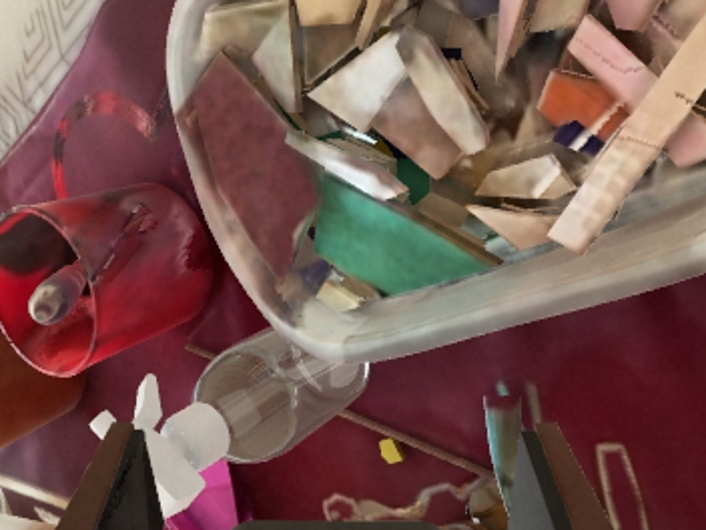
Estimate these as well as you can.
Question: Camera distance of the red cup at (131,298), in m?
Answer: Roughly 0.405 metres.

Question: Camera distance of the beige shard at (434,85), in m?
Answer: Roughly 0.311 metres.

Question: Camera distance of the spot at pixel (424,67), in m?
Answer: Roughly 0.311 metres.

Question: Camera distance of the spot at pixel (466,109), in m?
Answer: Roughly 0.307 metres.

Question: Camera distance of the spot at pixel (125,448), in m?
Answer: Roughly 0.144 metres.

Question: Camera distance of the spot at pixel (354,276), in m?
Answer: Roughly 0.363 metres.

